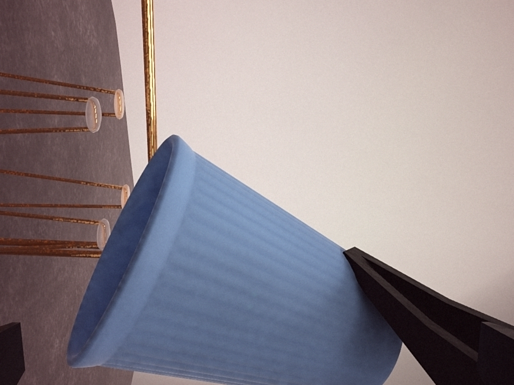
Question: How far must I translate sideways so my jaws align with the spot at pixel (11, 131) in centimetres? Digits only. Positive means right.
Answer: -14.5

Question: Check whether the gold wire cup rack at (92, 111) lies right of the TCP.
Answer: No

Question: Is the spot at pixel (10, 222) leftward or rightward of the gripper?
Answer: left

Question: For the fingers to point straight at the spot at pixel (277, 260), how much horizontal and vertical travel is needed in centimetres? Digits only. Use signs: + is right and down.
Answer: (0.7, -0.3)

Question: How far does the arm still need to advance before the fingertips are even with the gold wire cup rack at (92, 111) in centimetres? Digits only.
Answer: 16.7

